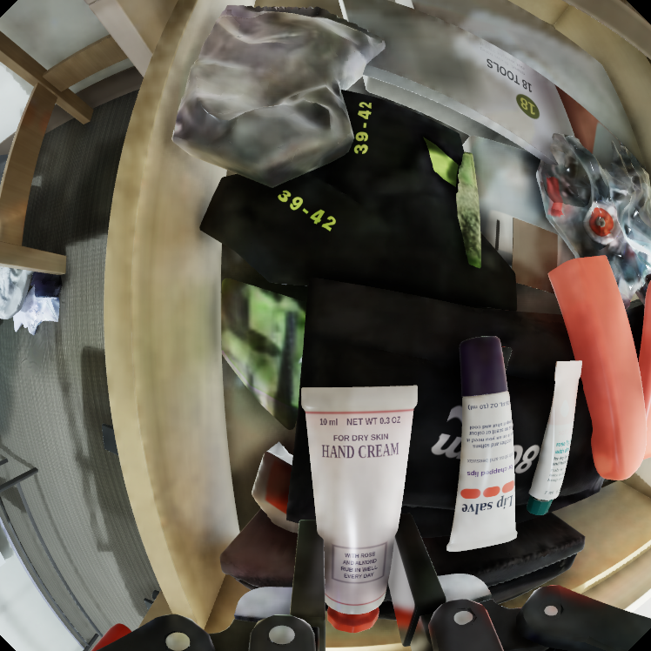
1. Does the brown tag near (x=533, y=269) lie farther from the camera than the red orange case near (x=614, y=424)? Format: JSON
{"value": true}
2. I wonder if the white lip salve tube near (x=481, y=519) is further away from the camera than the spot at pixel (x=435, y=294). Format: JSON
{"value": false}
3. From the camera's point of view, how much farther is the spot at pixel (x=184, y=364) than the spot at pixel (x=333, y=444)? I need it in m. Format: JSON
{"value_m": 0.040}
4. How far does the crumpled translucent bag near (x=232, y=104) lie from the point of view of this shot? I need it in m. Format: JSON
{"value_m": 0.083}
5. The spot at pixel (x=305, y=457) or the spot at pixel (x=134, y=248), farther from camera? Format: JSON
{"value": "spot at pixel (x=305, y=457)"}
